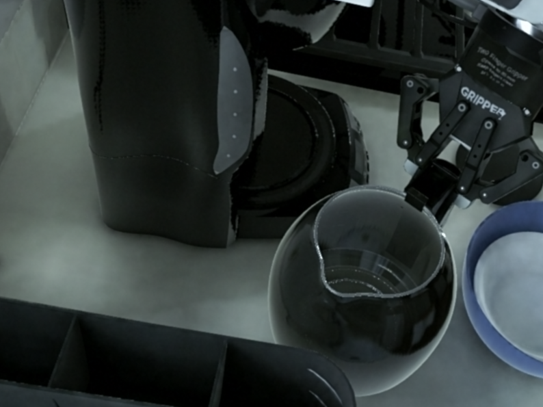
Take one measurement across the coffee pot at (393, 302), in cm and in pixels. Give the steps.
True size ≈ 16.8 cm
Opposite edges: (358, 395), (366, 184)
Apparent size = √((366 − 358)² + (395 − 184)²) = 211 px
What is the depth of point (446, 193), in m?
0.59
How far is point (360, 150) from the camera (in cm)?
73.6
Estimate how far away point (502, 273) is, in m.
0.71
